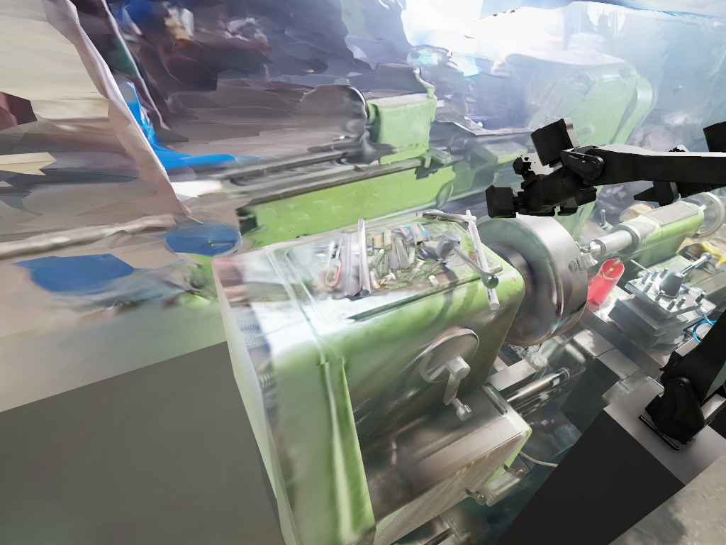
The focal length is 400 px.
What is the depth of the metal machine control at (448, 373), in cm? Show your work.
Physical size ≈ 10.8 cm
Endpoints: (419, 370), (467, 375)
Size in the image = √((467 − 419)² + (375 − 370)²) = 48 px
Depth = focal length × physical size / size in the image = 400 × 10.8 / 48 = 90.0 cm
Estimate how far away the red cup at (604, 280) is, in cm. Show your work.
Physical size ≈ 16.5 cm
Endpoints: (591, 303), (618, 259)
Size in the image = √((618 − 591)² + (303 − 259)²) = 52 px
Depth = focal length × physical size / size in the image = 400 × 16.5 / 52 = 126.9 cm
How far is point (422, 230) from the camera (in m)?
1.013
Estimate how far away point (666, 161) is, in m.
0.543
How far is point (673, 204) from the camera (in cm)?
151.7
